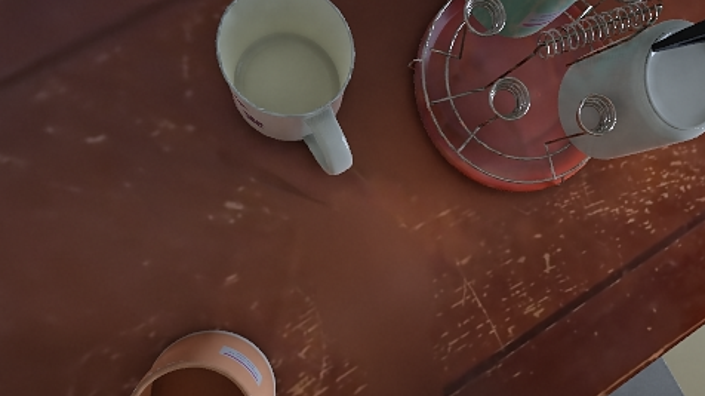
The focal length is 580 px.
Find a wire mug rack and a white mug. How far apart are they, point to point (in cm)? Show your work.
Wire mug rack: at (510, 138), depth ~ 51.3 cm
White mug: at (276, 27), depth ~ 44.9 cm
Difference in the image plane ~ 20.6 cm
Depth difference = 51.3 - 44.9 = 6.4 cm
Total distance = sqrt(difference in the image plane**2 + depth difference**2) = sqrt(20.6**2 + 6.4**2) = 21.6 cm
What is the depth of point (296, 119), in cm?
39.4
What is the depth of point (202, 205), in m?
0.463
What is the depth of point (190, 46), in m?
0.459
